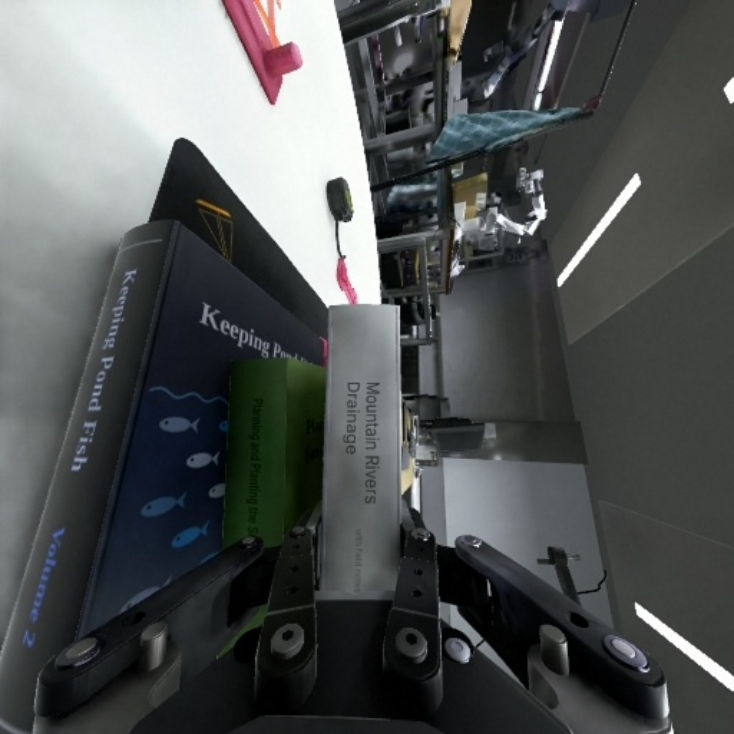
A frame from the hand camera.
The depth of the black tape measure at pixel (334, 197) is 49.3 centimetres.
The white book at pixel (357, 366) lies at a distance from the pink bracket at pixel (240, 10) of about 42.1 centimetres.
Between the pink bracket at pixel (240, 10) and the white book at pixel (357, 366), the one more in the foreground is the white book.
